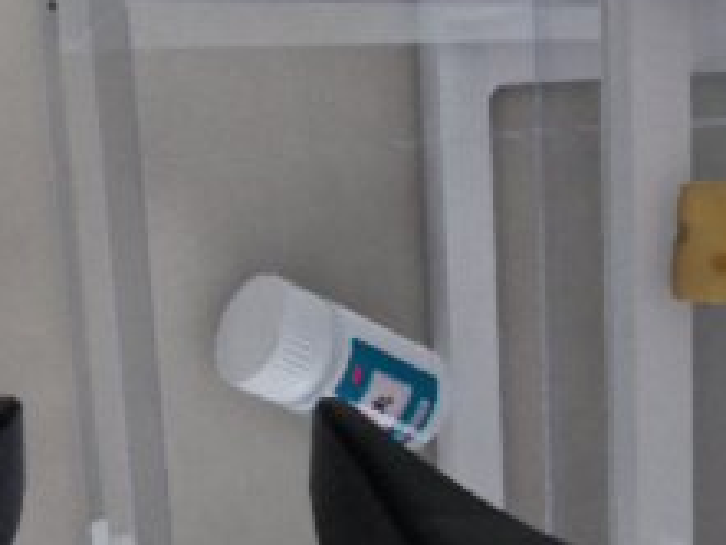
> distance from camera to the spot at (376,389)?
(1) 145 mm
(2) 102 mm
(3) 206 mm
3
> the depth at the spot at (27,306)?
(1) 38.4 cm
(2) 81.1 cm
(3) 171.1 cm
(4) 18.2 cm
4
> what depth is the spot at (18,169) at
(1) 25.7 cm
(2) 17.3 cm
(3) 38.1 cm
2
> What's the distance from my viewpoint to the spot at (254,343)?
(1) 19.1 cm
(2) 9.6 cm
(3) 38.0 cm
1
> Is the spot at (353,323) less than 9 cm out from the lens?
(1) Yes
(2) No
2
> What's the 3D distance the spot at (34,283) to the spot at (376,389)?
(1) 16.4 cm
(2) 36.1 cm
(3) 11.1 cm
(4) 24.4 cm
3
